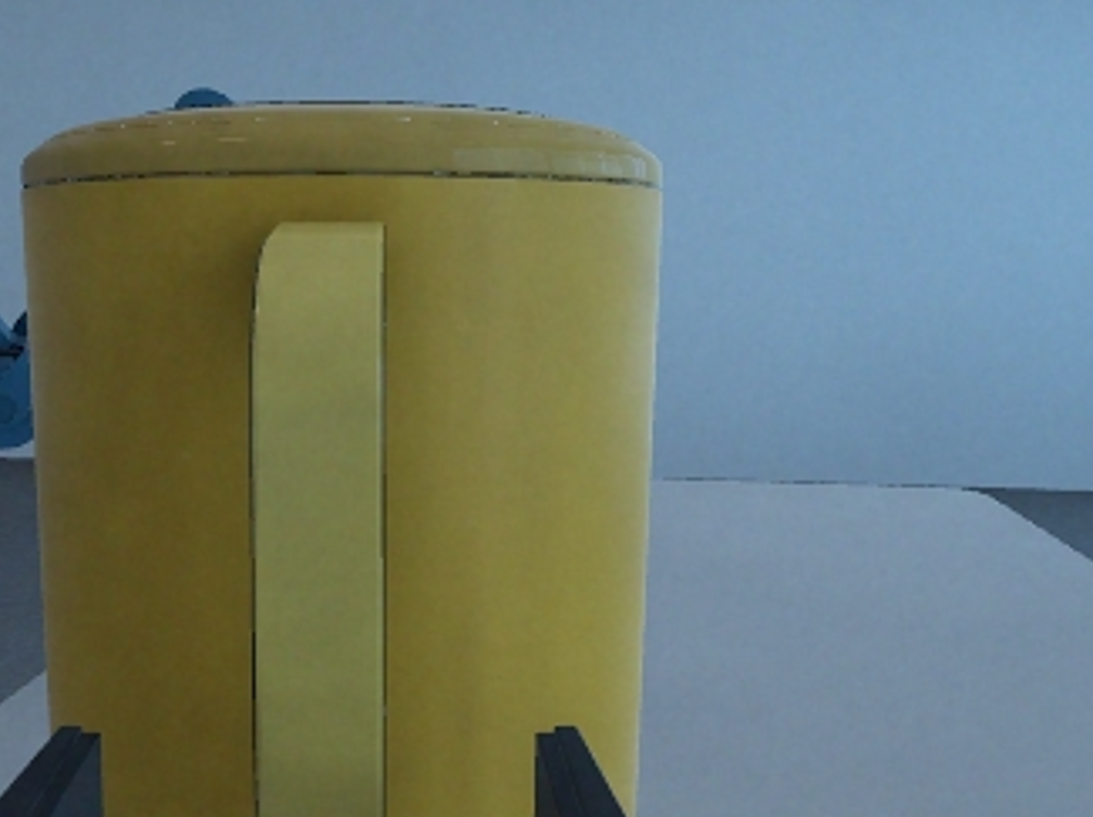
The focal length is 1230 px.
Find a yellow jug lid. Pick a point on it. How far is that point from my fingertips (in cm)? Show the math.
Where the fingertips would meet: at (318, 793), depth ≈ 20.7 cm
Yellow jug lid: at (257, 132), depth ≈ 22.2 cm
Ahead = object depth − fingertip depth = 22.2 − 20.7 = 1.5 cm
Right of the fingertips ≈ -1.2 cm
Down from the fingertips ≈ -11.4 cm
Straight-line distance = √(ahead² + right² + down²) = √(1.5² + (-1.2)² + (-11.4)²) = 11.6 cm
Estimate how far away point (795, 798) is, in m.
0.546
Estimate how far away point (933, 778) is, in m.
0.567
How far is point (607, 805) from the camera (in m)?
0.177
